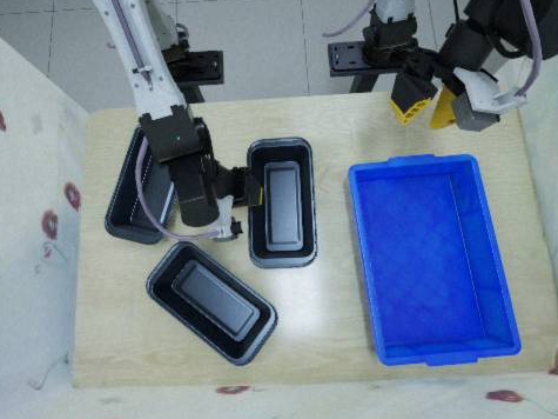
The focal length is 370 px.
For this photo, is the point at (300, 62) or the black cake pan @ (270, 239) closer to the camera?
The black cake pan @ (270, 239).
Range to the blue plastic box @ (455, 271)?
756 mm.
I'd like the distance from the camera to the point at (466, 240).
756 mm.
